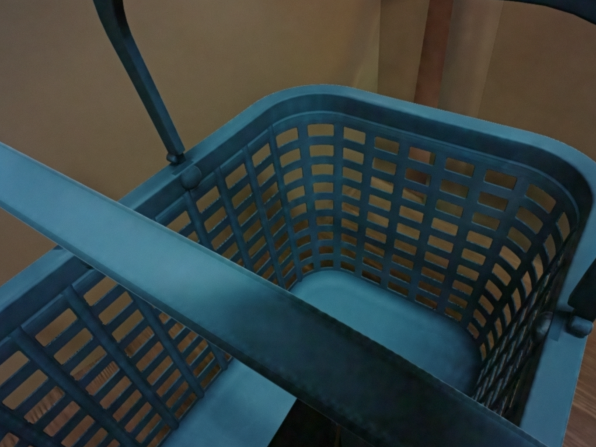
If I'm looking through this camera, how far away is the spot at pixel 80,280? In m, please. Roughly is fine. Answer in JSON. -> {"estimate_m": 0.29}
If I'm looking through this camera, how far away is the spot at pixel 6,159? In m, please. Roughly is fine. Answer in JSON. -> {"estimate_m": 0.06}
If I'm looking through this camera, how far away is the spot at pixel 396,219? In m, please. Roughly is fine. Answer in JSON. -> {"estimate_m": 0.45}
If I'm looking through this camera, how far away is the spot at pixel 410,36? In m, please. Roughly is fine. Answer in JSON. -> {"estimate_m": 0.55}
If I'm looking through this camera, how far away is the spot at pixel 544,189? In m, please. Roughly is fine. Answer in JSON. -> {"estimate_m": 0.33}
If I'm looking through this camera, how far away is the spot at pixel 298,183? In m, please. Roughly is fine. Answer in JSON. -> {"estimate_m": 0.46}
